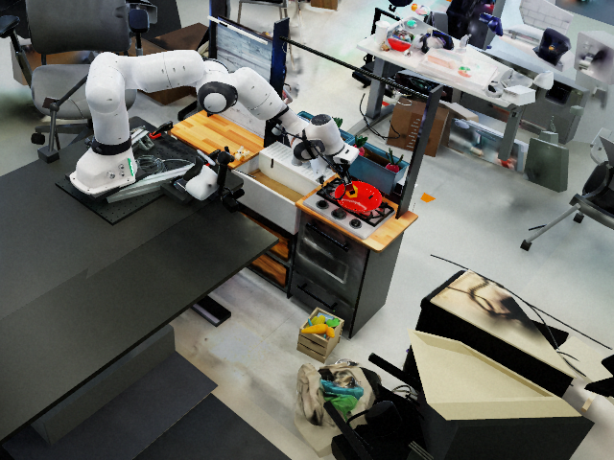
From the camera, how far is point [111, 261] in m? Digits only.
1.92
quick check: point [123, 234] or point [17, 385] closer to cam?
point [17, 385]
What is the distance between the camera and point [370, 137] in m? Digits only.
3.90
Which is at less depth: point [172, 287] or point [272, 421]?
point [172, 287]
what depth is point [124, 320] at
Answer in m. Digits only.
1.75
